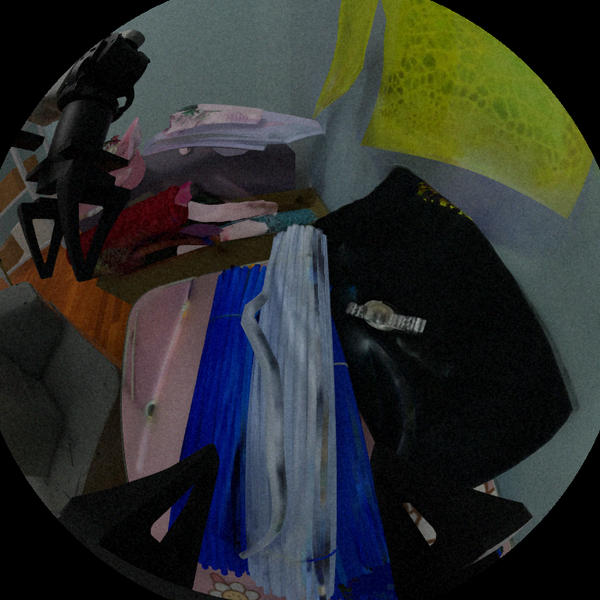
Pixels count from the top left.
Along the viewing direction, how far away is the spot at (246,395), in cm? I'd say 16.3cm.
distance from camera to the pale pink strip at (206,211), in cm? It's roughly 45.8cm from the lens.
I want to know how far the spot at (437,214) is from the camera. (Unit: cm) 17.2cm from the camera.
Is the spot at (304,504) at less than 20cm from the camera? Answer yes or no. Yes
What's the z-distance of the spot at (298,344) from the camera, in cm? 14.6cm from the camera.
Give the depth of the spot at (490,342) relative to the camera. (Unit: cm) Somewhere near 13.1cm.
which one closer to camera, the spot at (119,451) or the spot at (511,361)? The spot at (511,361), it seems.
